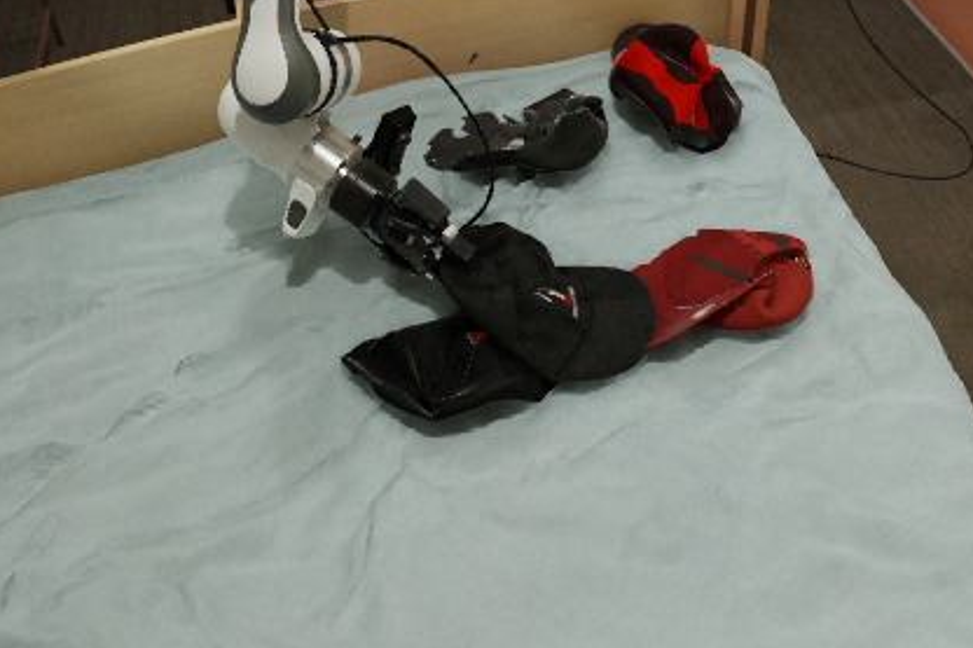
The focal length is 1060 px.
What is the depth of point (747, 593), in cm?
100.2
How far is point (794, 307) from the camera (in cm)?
120.1
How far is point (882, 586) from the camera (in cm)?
100.1
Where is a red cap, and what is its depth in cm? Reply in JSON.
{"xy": [716, 265], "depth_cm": 129.1}
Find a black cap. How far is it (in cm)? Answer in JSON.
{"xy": [571, 333], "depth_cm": 119.3}
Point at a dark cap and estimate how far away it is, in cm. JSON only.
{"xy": [429, 373], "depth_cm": 114.6}
